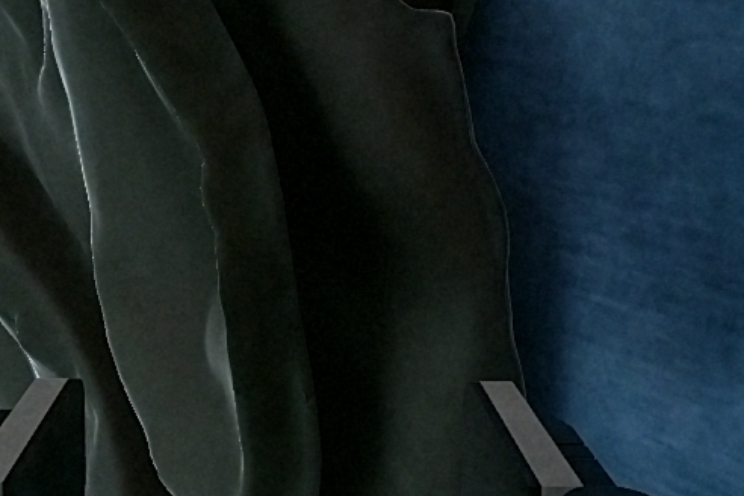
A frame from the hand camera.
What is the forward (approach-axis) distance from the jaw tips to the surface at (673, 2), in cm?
2.2 cm

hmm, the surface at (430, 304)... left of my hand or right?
right

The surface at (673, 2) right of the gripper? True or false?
true

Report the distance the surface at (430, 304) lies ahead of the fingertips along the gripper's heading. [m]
0.027 m

